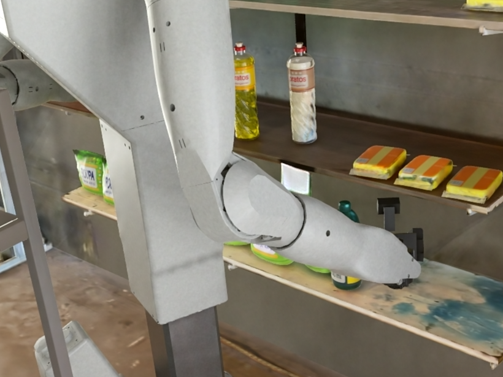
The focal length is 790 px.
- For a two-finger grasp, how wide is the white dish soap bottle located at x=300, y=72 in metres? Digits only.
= 0.06
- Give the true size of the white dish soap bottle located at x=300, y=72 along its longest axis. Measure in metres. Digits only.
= 0.22
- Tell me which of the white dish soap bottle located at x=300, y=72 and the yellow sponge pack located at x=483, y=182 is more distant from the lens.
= white dish soap bottle
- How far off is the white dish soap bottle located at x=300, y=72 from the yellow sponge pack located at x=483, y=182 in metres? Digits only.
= 0.50
